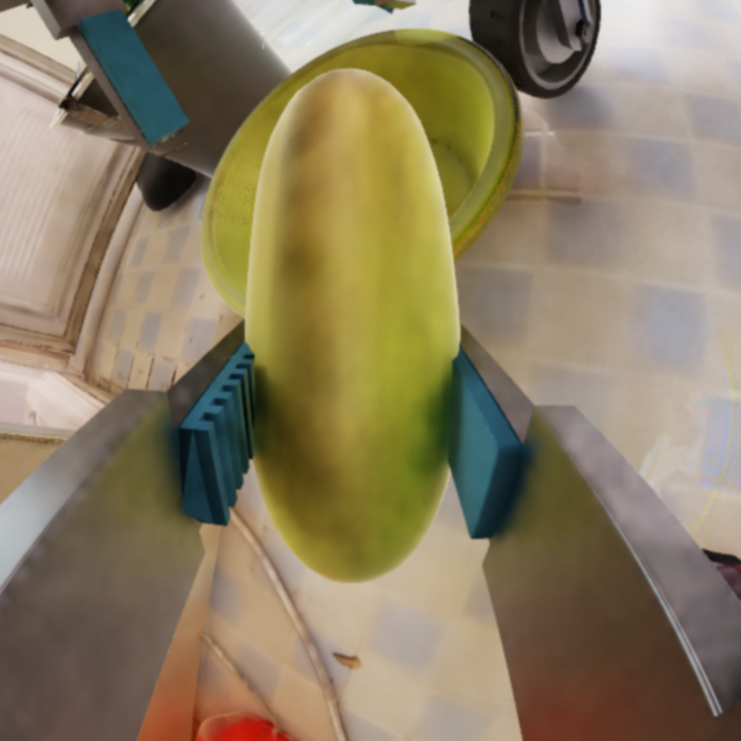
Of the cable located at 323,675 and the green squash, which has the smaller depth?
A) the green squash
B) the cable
A)

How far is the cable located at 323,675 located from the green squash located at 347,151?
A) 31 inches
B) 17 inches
B)

